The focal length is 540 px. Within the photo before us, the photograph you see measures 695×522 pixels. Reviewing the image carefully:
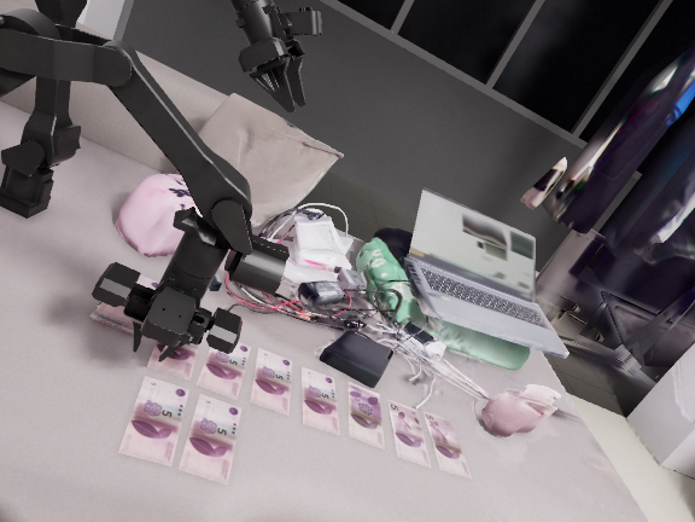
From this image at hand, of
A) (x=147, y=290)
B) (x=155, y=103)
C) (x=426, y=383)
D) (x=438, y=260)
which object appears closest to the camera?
(x=155, y=103)

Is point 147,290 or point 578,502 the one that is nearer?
point 147,290

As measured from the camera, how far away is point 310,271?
4.111 feet

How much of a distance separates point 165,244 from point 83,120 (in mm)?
509

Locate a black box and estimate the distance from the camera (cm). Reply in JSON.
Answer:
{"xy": [363, 357], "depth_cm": 100.1}

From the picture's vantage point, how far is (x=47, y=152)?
0.864 metres

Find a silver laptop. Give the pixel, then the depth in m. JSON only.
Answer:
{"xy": [472, 264], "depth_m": 1.439}

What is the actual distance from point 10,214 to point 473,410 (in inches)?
36.36

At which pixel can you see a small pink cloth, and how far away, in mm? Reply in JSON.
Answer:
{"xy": [500, 412], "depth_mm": 1043}

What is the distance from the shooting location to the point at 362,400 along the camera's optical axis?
93.6 cm

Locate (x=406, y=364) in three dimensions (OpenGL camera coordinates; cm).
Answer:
(12.2, -21.4, -111.9)

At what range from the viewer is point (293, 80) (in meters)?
0.866

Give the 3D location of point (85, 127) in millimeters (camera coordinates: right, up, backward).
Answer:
(-626, 318, -1290)

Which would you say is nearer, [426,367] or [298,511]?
[298,511]

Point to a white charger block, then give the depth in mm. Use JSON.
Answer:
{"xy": [307, 236], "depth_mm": 1236}

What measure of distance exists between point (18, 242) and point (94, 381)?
313 mm

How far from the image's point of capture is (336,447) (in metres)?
0.807

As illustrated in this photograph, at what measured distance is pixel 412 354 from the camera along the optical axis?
116.7 centimetres

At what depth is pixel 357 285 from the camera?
1.242 m

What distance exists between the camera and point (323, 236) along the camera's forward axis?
1.244m

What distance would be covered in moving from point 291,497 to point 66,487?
0.272 meters

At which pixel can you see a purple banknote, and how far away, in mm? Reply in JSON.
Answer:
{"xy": [163, 412], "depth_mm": 704}
